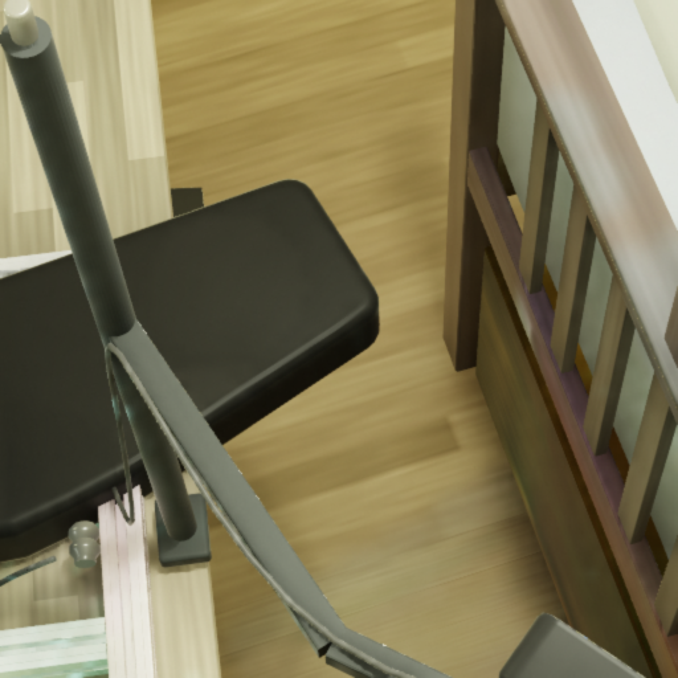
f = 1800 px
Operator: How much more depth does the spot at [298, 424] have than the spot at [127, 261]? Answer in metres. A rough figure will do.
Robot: 0.9 m
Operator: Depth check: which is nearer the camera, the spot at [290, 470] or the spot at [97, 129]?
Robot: the spot at [97, 129]
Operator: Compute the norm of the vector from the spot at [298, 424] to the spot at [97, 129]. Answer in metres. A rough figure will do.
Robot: 0.8 m
